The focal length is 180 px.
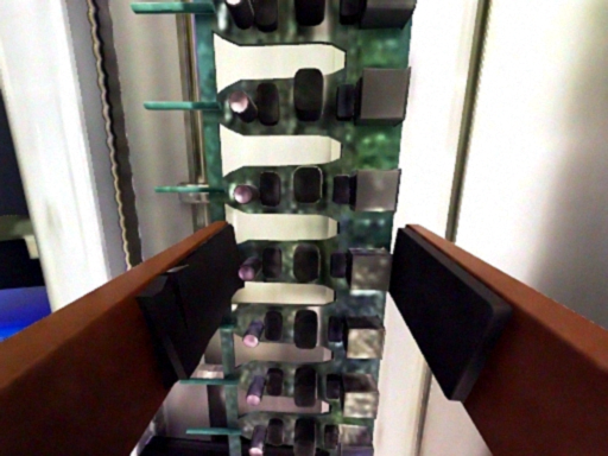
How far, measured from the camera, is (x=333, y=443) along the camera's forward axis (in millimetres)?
84

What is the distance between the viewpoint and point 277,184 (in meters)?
0.065

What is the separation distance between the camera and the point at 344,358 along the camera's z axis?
0.260ft

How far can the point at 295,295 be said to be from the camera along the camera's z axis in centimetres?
25.1

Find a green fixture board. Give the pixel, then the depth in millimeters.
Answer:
[365,106], 55 millimeters

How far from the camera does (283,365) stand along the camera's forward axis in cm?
8.2

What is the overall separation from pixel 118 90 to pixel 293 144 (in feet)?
0.493

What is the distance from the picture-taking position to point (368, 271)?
0.208 ft

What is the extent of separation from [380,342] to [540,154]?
0.455ft

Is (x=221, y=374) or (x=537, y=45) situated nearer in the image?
(x=537, y=45)

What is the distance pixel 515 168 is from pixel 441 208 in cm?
4.5

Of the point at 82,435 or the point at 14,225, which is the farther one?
the point at 14,225

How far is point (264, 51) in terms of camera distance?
8.11 inches

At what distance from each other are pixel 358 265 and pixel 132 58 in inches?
9.02

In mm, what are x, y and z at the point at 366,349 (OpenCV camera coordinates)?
(24, 46, 69)

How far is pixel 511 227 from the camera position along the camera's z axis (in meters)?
0.109

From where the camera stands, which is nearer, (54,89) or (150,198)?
(54,89)

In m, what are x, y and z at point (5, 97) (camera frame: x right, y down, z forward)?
(-0.186, -0.081, 0.113)
